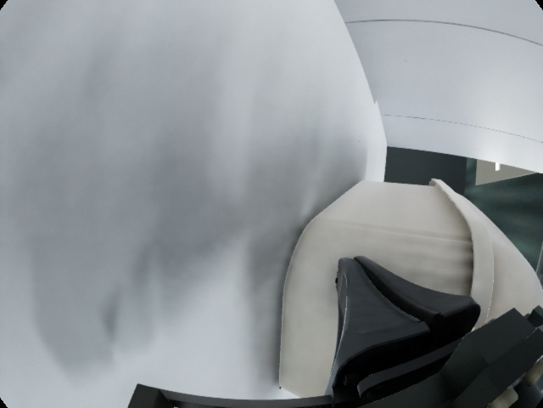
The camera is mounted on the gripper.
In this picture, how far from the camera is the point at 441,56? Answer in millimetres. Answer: 249 millimetres.
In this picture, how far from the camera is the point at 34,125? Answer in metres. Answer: 0.031 metres.
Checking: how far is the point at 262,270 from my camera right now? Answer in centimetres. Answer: 13.5 centimetres.
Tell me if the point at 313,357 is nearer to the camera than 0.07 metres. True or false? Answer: False.
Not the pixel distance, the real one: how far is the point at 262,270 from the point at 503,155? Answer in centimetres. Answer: 102.7 centimetres.
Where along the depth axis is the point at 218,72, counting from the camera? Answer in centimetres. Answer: 8.1 centimetres.
